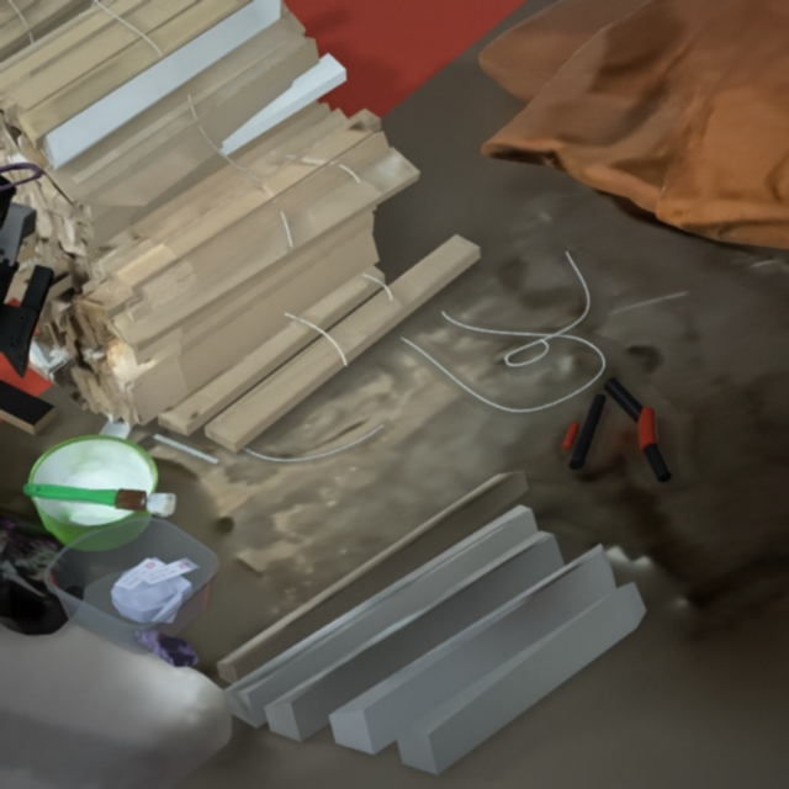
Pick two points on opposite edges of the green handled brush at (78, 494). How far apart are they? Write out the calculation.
Actual size ≈ 17.1 cm
Opposite edges: (23, 488), (175, 505)
Size in the image = √((175 - 23)² + (505 - 488)²) = 153 px
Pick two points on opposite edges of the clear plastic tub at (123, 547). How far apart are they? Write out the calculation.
Actual size ≈ 15.7 cm
Opposite edges: (74, 540), (193, 620)
Size in the image = √((193 - 74)² + (620 - 540)²) = 143 px
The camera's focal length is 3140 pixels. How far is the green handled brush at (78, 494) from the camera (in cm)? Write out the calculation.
Distance from the camera = focal length × actual size / size in the image = 3140 × 17.1 / 153 = 350.9 cm
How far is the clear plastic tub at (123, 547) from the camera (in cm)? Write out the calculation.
Distance from the camera = focal length × actual size / size in the image = 3140 × 15.7 / 143 = 344.7 cm
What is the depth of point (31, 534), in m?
3.438
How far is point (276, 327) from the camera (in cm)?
370.3
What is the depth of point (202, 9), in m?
3.694
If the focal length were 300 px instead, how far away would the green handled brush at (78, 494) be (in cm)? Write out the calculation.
Distance from the camera = focal length × actual size / size in the image = 300 × 17.1 / 153 = 33.5 cm
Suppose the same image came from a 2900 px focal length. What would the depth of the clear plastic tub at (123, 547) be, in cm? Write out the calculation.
Distance from the camera = focal length × actual size / size in the image = 2900 × 15.7 / 143 = 318.4 cm
